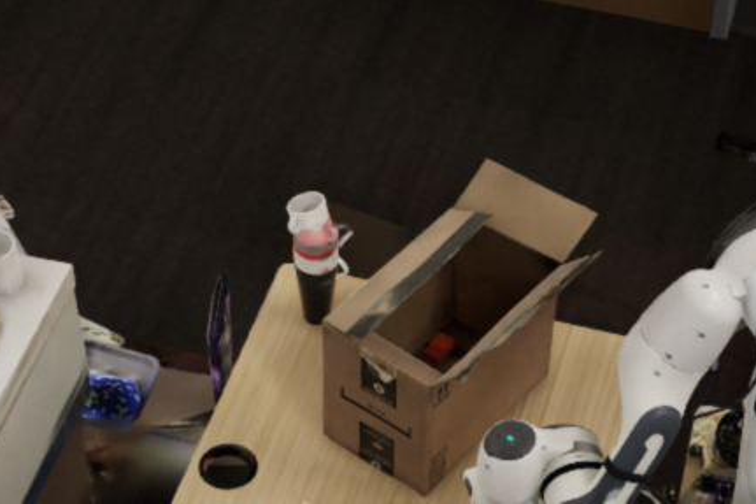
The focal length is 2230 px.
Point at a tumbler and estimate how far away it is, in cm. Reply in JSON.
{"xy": [321, 297], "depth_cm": 368.9}
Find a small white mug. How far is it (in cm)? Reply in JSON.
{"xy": [313, 213], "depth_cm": 357.1}
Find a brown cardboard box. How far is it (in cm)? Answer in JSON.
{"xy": [388, 418], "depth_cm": 343.1}
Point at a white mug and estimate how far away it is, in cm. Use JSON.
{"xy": [6, 267], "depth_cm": 351.3}
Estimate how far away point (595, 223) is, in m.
5.08
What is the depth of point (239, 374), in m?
3.67
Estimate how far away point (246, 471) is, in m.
4.06
